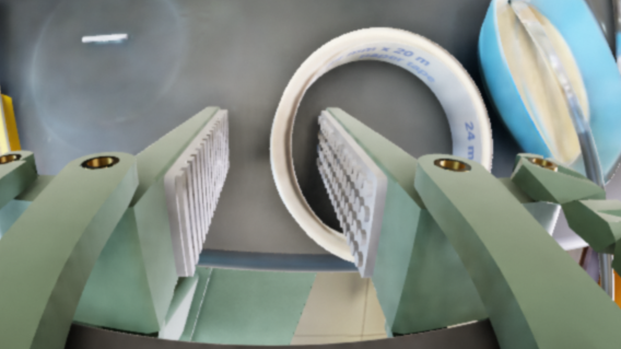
1. Approach-axis distance from fingertips to the surface at (62, 159), please. Use centimeters. Roughly is fine.
About 1 cm
2. State the up/down offset of the white tape roll at (448, 80) from the gripper's pointing line in the gripper's frame. Use centimeters. Roughly is fine.
Up 2 cm
3. How far left/right must the TCP travel to sit in line with the white tape roll at (448, 80), in centimeters? Roughly is fine.
Right 7 cm
4. The surface at (62, 159) on the left side of the tool?
Yes
5. vertical distance from gripper axis to the surface at (62, 159) (tool frame), in centimeters? Roughly is fine.
Down 1 cm
